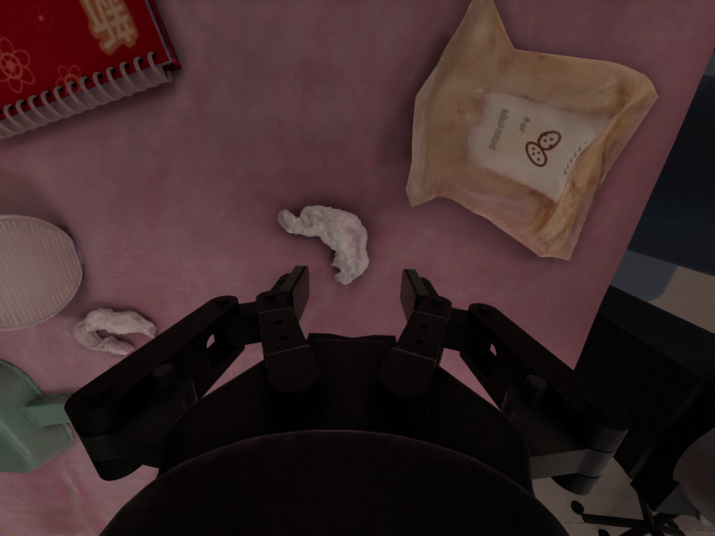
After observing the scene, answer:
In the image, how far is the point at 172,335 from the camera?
87 mm

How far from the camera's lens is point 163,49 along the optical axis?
0.493ft

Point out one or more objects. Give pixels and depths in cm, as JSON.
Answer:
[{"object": "tan snack bag", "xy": [554, 135], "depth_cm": 13.8}, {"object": "crumpled white scrap", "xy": [350, 229], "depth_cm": 18.0}]

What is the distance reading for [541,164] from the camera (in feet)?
0.455

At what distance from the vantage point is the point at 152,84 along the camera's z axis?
0.157 metres

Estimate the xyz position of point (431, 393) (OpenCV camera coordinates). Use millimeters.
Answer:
(20, 33, 69)

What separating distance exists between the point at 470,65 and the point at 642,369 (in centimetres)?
37.3

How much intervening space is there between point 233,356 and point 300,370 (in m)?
0.061

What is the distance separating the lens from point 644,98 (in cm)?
15.4

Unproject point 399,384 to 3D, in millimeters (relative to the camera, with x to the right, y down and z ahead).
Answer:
(10, 27, 60)

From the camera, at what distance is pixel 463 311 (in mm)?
117

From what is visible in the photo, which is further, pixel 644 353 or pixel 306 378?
pixel 644 353

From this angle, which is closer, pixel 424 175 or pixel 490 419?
pixel 490 419

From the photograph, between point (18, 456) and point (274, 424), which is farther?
point (18, 456)

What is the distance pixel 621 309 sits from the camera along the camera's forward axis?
37.4cm

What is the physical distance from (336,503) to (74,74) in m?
0.253

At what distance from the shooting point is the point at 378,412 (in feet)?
0.203

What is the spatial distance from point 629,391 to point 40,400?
0.629 metres
